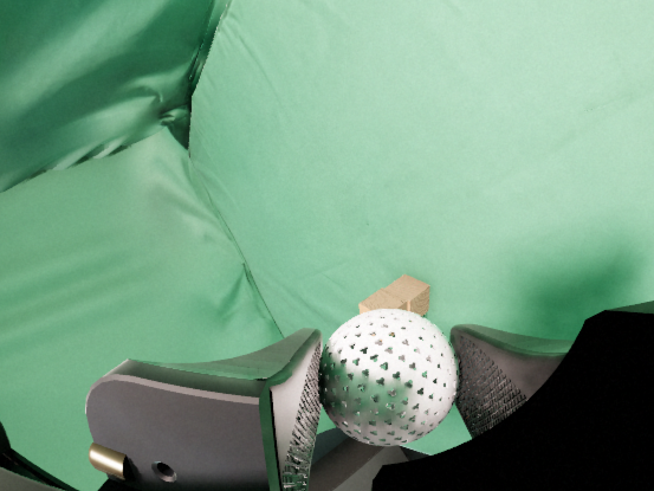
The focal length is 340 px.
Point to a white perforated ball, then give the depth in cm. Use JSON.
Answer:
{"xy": [329, 393], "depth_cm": 8.0}

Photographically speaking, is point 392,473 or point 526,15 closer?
point 392,473

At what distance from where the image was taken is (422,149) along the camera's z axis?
240mm

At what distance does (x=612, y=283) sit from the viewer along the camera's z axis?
15.9 cm

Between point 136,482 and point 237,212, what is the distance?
599 mm

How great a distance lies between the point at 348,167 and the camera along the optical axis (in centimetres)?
31.6

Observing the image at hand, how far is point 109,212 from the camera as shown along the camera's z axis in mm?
633

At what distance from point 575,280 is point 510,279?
0.051 meters

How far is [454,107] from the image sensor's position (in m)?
0.203

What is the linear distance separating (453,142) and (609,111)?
0.362 feet

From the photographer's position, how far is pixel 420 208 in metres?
0.266

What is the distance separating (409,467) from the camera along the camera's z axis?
0.55 inches

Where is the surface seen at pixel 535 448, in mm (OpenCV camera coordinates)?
(11, 11, 13)

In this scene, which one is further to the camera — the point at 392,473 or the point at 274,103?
the point at 274,103

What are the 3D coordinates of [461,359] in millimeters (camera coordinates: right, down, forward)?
(36, 32, 85)

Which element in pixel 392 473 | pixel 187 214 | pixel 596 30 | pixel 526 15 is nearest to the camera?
pixel 392 473

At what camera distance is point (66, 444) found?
0.467 meters
